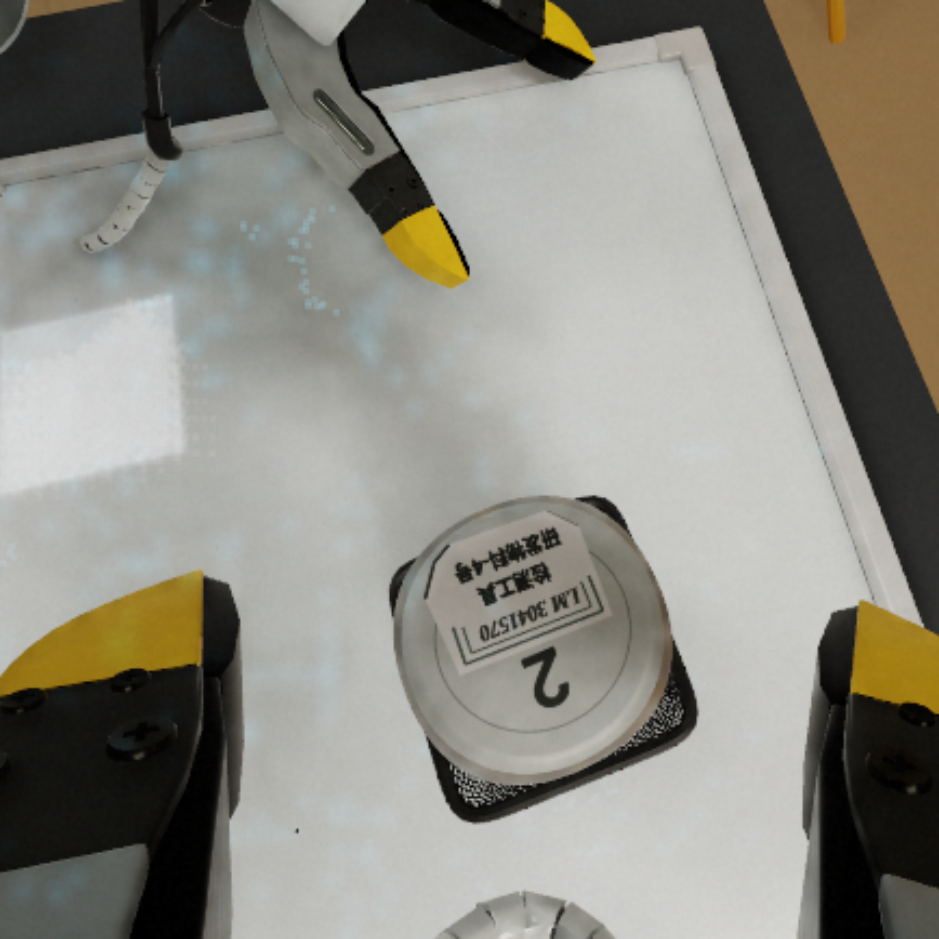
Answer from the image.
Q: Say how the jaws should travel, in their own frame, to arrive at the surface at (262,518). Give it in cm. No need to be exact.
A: Left by 14 centimeters, then down by 6 centimeters, then forward by 20 centimeters
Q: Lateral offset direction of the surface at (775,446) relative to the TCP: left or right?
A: Right
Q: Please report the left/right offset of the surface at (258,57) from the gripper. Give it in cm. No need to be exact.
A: Left by 12 centimeters
